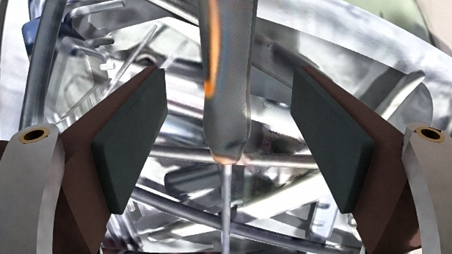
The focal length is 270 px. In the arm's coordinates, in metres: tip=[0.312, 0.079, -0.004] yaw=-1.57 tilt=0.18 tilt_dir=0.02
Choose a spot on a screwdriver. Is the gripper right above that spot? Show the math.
Screwdriver: at (227, 103)
Spot straight below the gripper: (229, 86)
Error right in the picture ≈ -0.001 m
Error up in the picture ≈ -0.007 m
Picture right, in the arm's axes = (cos(yaw), sin(yaw)) = (cos(-1.57), sin(-1.57)) = (0.001, -1.000)
Picture up, in the arm's axes = (-sin(yaw), cos(yaw)) = (1.000, 0.001)
Move = error right × picture right + error up × picture up = -0.001 × (0.001, -1.000) + (-0.007) × (1.000, 0.001) = (-0.007, 0.001) m
Target = tip + move = (0.312, 0.079) + (-0.007, 0.001) = (0.305, 0.080) m
Length of the move = √((-0.007)² + 0.001²) = 0.007 m
Lined up (within 0.02 m)? 0.007 < 0.02, so yes
